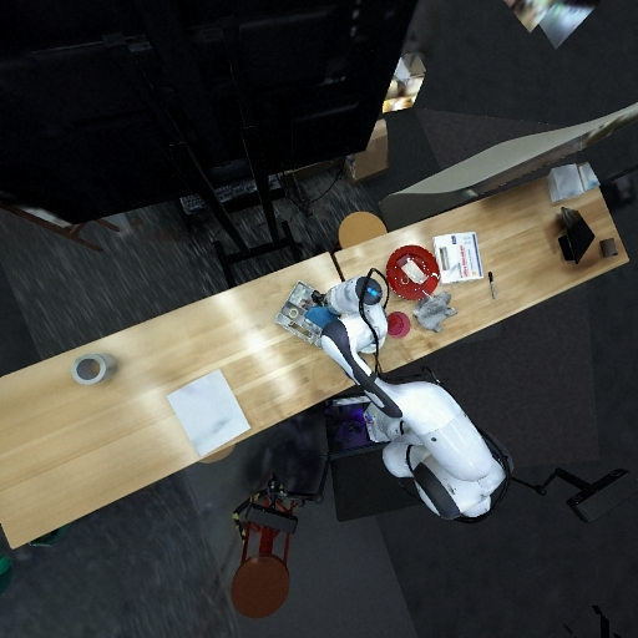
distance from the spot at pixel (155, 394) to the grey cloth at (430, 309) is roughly 120.8 cm
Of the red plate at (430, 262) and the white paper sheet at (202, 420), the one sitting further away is the red plate.
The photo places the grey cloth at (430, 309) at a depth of 89.5 cm.
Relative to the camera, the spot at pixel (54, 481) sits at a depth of 74.3 cm.
